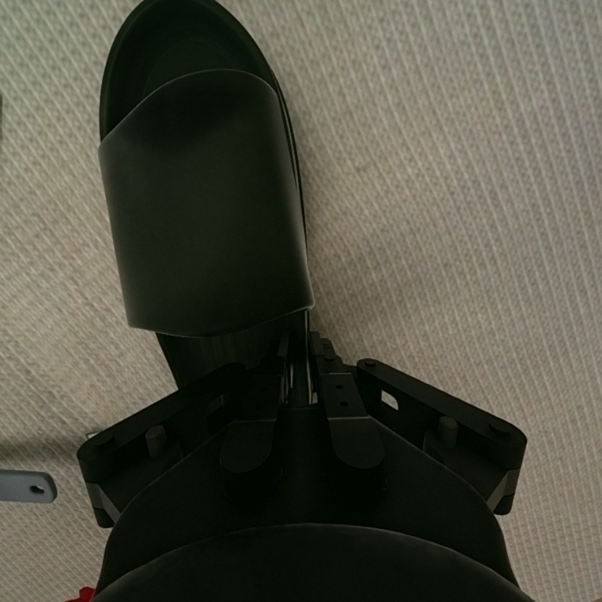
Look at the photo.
Guess how far the gray brush near x=22, y=492 is from the lens. [cm] Digits only. Answer: 17.5
Find the depth of the surface at x=551, y=274. [cm] Digits only. Answer: 18.5
What's the distance from my viewpoint to the surface at x=37, y=317, in cm? Digits only. Answer: 18.9
